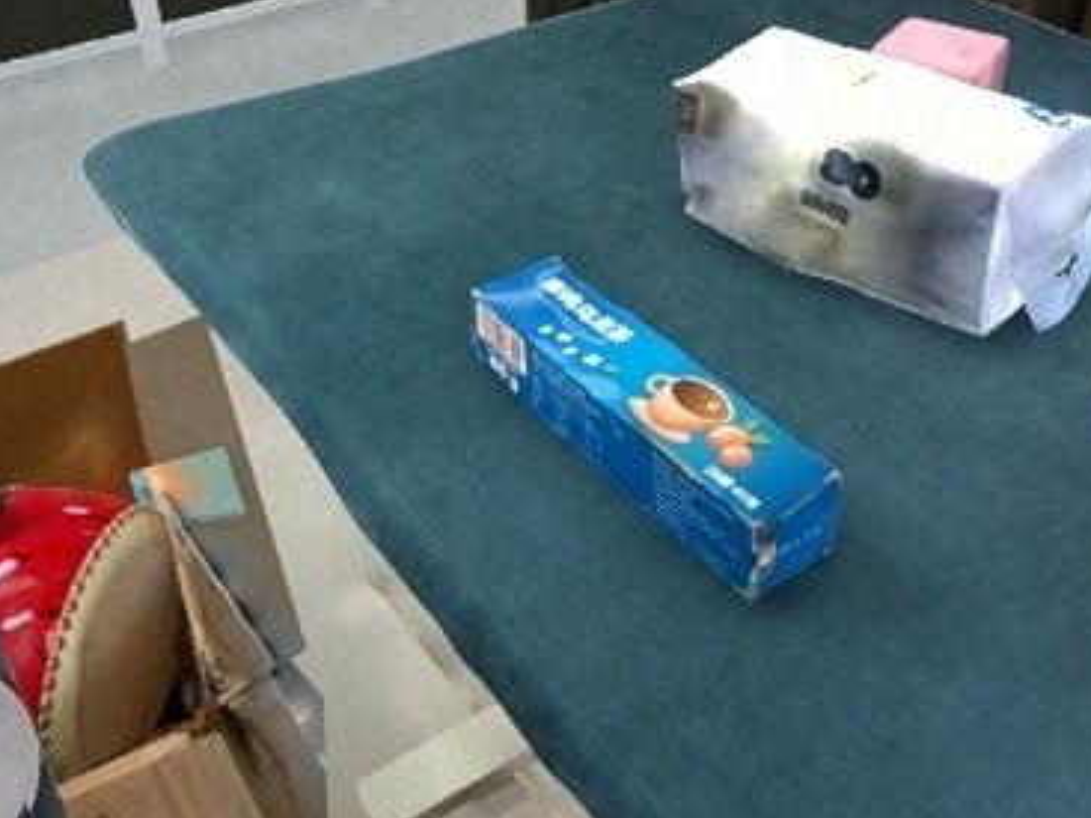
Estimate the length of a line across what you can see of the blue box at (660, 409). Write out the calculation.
Real size ≈ 6.6 cm
Edges: (605, 472), (699, 366)
Apparent size = sqrt((699 - 605)^2 + (472 - 366)^2) = 142 px
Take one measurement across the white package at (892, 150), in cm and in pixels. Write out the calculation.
Real size ≈ 12.6 cm
Edges: (852, 285), (918, 65)
Apparent size = sqrt((918 - 852)^2 + (285 - 65)^2) = 230 px
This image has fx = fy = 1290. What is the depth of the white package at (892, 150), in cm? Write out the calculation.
Distance = focal length * real size / apparent size = 1290 * 12.6 / 230 = 70.7 cm
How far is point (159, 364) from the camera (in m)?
1.235
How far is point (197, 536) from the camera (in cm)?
104.9
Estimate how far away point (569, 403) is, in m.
0.605
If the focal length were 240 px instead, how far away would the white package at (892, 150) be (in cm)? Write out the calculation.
Distance = focal length * real size / apparent size = 240 * 12.6 / 230 = 13.1 cm
